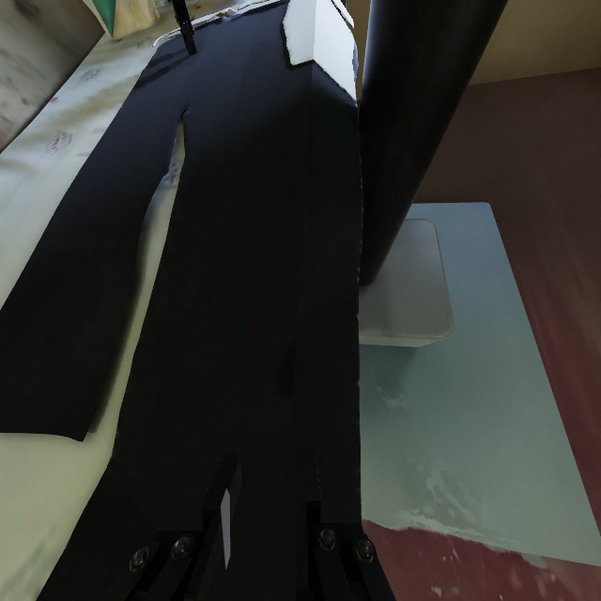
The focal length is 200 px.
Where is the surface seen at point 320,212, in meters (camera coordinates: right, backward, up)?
(0.020, -0.192, 0.085)

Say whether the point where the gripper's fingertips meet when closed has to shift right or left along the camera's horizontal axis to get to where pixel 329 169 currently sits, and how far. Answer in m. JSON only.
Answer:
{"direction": "right", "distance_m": 0.045}

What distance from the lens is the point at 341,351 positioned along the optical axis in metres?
0.166

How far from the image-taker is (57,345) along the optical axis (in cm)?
17.2

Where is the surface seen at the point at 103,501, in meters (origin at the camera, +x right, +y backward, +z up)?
(-0.120, -0.121, -0.123)

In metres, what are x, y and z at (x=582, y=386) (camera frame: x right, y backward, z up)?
(1.026, -0.720, -0.312)

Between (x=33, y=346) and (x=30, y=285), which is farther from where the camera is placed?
(x=30, y=285)

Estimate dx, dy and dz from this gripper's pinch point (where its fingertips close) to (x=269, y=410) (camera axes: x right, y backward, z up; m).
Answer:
(-0.006, -0.043, 0.000)

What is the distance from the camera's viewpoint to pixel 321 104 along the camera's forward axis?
24.3 cm

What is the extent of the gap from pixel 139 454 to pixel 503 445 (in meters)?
1.065

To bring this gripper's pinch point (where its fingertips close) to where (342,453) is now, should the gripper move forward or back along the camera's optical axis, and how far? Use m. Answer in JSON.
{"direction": "forward", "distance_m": 0.057}

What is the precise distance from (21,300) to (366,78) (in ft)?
1.499

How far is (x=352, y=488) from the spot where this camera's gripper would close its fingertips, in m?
0.097

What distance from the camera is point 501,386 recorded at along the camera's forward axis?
2.452 ft

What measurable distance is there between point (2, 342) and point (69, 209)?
156mm

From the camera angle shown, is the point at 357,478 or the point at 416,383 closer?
the point at 357,478

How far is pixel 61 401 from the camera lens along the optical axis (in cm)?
15.3

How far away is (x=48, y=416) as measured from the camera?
15.1 centimetres

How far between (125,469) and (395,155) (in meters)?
0.437

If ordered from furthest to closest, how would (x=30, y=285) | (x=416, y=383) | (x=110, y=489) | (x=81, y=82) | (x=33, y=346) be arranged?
(x=416, y=383), (x=81, y=82), (x=30, y=285), (x=33, y=346), (x=110, y=489)

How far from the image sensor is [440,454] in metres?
0.704

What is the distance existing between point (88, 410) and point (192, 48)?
0.551 meters

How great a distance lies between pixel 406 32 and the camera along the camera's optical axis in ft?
0.623

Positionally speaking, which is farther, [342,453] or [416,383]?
[416,383]

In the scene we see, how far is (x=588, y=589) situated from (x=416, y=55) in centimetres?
132.8

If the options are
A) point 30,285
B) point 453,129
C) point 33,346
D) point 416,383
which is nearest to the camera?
point 33,346

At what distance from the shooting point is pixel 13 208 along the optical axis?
27.0 cm
